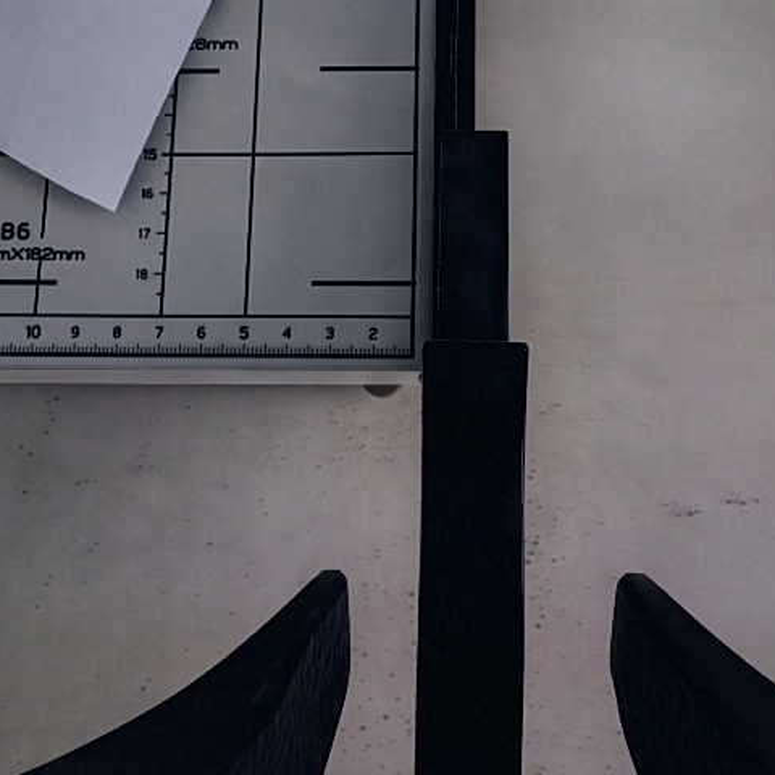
1. For pixel <204, 427>, what's the left/right correction for the gripper in centimeters? Leave out the unit. Use signs: + is right.
-8
2. How far does the TCP still need to travel forward to reach the level of pixel <527, 5> in centimeters? Leave out the unit.
11
3. Horizontal and vertical move so the jaws point at pixel <373, 472> in centimeters? Leave out the unit. Use signs: + is right and up.
[-3, 1]
4. Looking at the image, is pixel <527, 5> situated on the gripper's left or right?
right
5. Along the approach axis only, how far from the fingertips to pixel <204, 427> in centimeters? Leave out the unit.
6
